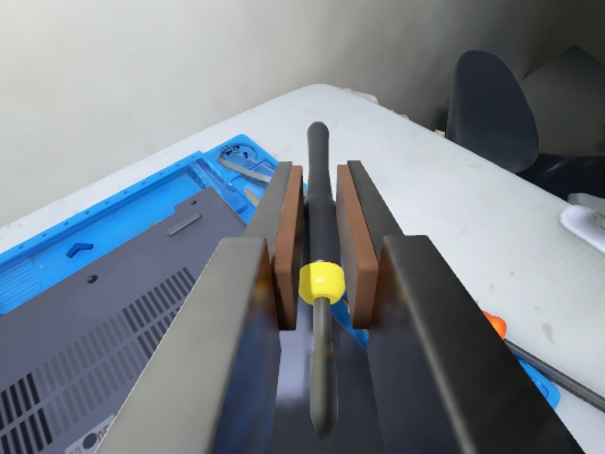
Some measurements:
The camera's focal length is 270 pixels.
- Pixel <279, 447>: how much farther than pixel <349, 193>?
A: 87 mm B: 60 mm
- B
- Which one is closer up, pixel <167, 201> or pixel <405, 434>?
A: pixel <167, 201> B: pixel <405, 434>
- B
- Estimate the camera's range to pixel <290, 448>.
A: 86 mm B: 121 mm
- B
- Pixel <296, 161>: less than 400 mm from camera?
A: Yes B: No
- A
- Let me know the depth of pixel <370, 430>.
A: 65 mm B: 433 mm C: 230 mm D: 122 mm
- D
